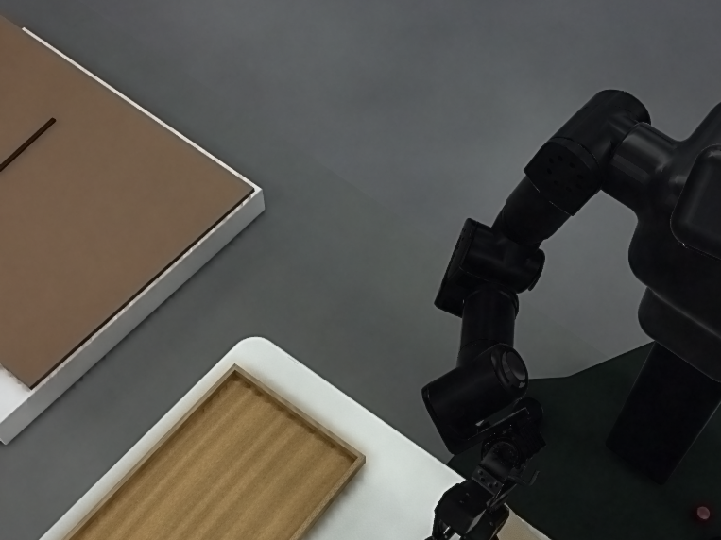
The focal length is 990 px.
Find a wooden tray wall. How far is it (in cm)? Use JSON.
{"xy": [320, 430], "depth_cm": 151.4}
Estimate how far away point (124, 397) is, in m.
2.37
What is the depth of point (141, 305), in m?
2.44
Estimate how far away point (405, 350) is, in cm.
251.7
